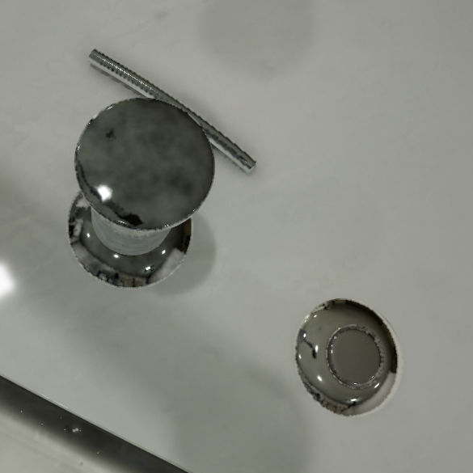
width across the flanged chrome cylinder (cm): 4
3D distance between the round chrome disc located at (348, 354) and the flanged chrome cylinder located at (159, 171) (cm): 12
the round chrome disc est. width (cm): 2
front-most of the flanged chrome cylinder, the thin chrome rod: flanged chrome cylinder
